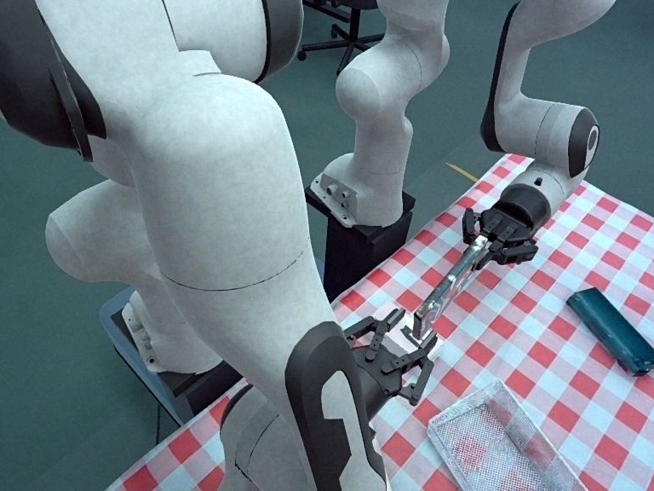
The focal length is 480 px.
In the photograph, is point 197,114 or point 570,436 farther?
point 570,436

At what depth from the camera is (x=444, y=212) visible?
113.2 cm

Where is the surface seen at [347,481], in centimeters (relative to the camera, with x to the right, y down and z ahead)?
(1.7, 19.3, 39.4)

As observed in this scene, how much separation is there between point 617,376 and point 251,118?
88.9cm

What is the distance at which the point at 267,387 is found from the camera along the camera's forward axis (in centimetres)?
33.4

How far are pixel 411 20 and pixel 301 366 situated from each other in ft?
1.985

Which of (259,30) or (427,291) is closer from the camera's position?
(259,30)

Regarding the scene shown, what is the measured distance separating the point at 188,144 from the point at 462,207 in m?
0.980

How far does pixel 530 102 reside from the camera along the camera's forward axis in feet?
2.666

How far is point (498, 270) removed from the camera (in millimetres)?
1025

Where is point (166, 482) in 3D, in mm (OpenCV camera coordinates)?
(-246, 361, 720)

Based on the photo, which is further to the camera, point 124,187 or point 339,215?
point 339,215

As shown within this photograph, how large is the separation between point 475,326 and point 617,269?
1.191ft

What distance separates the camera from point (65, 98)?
0.816 feet

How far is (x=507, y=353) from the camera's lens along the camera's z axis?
898mm

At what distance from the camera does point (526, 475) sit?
76.0 cm

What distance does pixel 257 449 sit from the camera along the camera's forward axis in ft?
1.474

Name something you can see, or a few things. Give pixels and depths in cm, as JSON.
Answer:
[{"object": "white wire mesh basket", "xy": [441, 413], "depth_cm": 76.8}, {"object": "dark teal case", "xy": [610, 326], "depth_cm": 90.9}]
